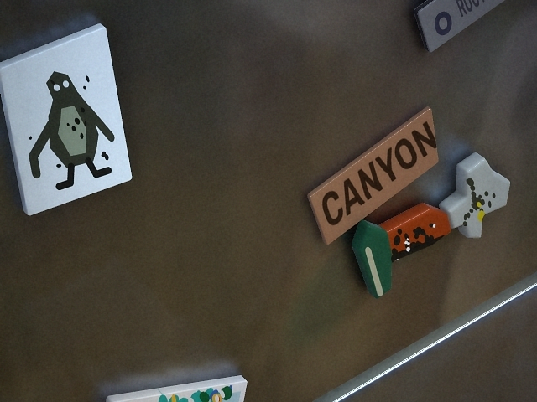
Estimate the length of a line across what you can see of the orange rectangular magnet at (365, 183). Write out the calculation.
Real span ~ 8.4 cm
Opposite edges: (316, 220), (434, 132)
Span in the image = sqrt((434 - 316)**2 + (220 - 132)**2) = 147 px
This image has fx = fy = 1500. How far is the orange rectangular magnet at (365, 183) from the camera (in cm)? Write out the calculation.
Depth = focal length * real span / span in the image = 1500 * 8.4 / 147 = 85.7 cm
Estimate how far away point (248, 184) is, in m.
0.758
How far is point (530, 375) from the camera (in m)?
1.039
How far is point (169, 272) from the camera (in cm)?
75.6
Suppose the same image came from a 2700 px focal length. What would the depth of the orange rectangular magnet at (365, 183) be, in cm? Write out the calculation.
Depth = focal length * real span / span in the image = 2700 * 8.4 / 147 = 154.3 cm
